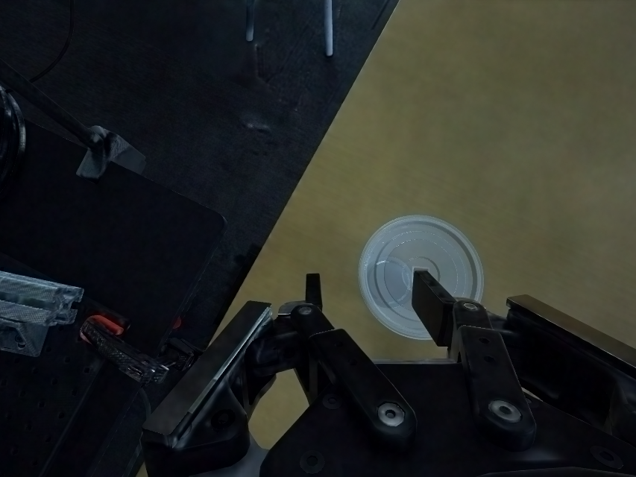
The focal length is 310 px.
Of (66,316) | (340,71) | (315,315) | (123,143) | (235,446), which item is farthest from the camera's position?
(340,71)

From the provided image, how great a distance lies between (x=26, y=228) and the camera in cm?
37.6

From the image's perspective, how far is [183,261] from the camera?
0.367m

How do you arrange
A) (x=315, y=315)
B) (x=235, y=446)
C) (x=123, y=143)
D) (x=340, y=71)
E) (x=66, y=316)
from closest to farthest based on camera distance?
(x=235, y=446) < (x=315, y=315) < (x=66, y=316) < (x=123, y=143) < (x=340, y=71)

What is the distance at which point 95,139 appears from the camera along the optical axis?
368 millimetres

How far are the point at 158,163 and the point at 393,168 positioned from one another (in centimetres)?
107.5

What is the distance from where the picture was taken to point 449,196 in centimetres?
38.4

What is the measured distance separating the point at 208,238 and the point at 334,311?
6.86 inches

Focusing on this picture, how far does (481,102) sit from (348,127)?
177 mm

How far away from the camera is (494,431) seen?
0.223 feet

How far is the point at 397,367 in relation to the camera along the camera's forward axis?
3.64 inches

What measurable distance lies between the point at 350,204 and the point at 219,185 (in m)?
0.892

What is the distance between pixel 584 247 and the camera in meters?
0.373

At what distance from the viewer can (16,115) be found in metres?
0.398

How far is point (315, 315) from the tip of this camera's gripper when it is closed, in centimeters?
6.1

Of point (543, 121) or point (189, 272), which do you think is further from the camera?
point (543, 121)

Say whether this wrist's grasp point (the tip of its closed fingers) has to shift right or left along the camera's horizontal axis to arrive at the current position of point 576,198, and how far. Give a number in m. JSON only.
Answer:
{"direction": "right", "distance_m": 0.289}

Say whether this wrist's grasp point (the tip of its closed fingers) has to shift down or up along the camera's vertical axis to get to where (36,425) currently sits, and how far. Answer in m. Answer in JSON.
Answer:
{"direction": "down", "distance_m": 0.172}

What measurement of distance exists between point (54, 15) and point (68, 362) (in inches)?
66.32

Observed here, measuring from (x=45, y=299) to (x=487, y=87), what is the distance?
0.573 meters

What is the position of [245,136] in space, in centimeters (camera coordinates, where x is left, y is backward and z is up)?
(28.2, -119.4, 39.6)

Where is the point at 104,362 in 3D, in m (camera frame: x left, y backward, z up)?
(0.236, -0.335, -0.137)

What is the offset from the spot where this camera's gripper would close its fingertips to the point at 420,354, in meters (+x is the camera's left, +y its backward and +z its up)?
(-0.089, -0.177, -0.104)

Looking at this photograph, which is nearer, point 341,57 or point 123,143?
point 123,143

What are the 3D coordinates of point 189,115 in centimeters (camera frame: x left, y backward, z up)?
(51.1, -121.1, 48.9)

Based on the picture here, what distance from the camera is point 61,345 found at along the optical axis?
1.109 ft

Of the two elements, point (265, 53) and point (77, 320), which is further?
point (265, 53)
